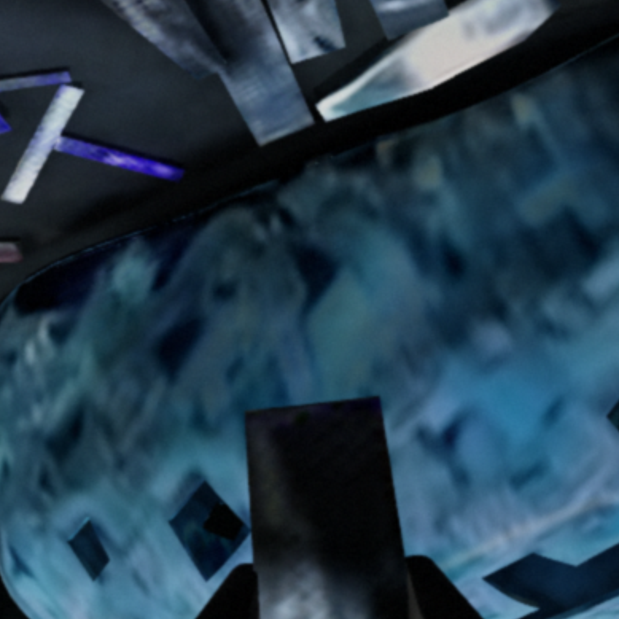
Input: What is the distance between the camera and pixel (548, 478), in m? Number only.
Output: 0.17
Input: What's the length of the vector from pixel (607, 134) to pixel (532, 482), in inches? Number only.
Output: 3
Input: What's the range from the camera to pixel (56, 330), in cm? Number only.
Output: 23
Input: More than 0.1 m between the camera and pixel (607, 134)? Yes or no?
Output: yes
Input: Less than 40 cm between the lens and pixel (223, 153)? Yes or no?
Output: yes
